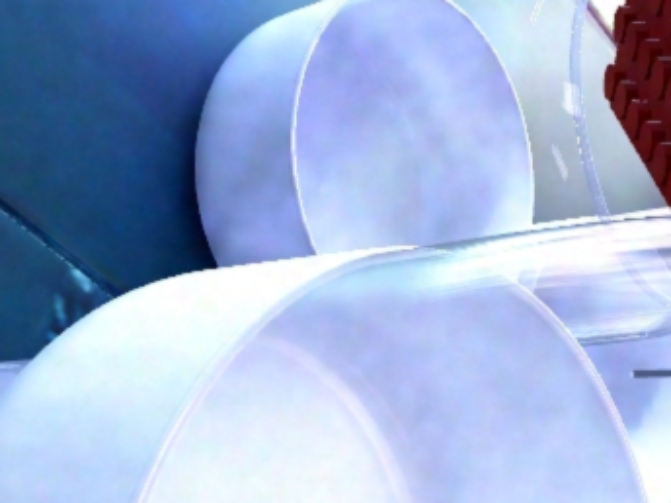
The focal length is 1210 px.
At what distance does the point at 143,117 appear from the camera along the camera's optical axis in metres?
0.54

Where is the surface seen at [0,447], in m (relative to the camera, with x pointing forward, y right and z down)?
(0.223, -0.063, 0.037)

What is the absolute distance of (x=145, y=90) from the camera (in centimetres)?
54.4

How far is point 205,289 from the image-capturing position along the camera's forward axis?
0.24 metres

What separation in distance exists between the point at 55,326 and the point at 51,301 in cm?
1.1

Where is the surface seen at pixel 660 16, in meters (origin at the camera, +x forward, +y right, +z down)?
(0.092, 0.024, -0.018)

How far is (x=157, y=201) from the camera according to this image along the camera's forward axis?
0.54m

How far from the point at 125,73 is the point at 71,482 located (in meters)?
0.36

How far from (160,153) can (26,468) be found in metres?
0.35

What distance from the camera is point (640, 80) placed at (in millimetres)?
99

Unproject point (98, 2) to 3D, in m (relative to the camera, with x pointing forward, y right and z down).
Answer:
(0.529, -0.105, -0.111)

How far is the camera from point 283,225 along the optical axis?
0.51m

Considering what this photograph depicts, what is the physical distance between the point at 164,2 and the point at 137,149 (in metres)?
0.07

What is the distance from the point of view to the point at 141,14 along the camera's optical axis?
546mm

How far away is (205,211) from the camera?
544 mm

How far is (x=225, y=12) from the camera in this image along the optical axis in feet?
1.92

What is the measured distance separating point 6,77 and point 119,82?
59mm
